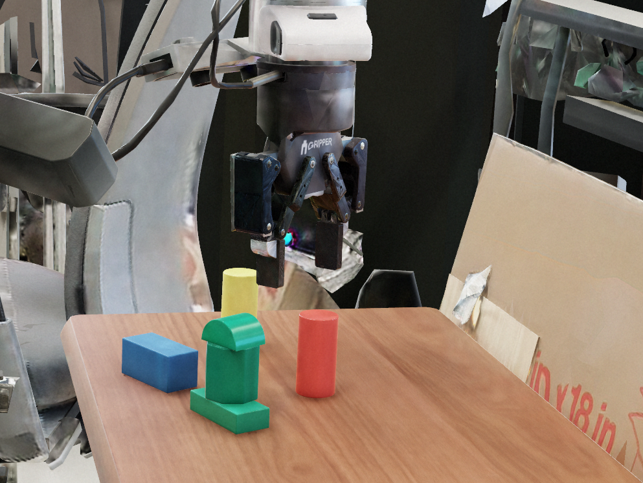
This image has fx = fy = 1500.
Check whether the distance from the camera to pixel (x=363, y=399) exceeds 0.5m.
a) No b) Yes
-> b
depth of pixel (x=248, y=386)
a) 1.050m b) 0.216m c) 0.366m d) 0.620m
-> a
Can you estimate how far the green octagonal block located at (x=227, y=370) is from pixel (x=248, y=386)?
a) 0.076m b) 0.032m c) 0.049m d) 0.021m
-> d
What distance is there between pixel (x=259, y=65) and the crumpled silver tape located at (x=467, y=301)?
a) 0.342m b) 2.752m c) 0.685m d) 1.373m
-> a
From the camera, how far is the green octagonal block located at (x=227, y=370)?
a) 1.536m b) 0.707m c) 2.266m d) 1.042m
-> d
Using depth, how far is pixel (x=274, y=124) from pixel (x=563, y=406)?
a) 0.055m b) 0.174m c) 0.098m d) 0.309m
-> d
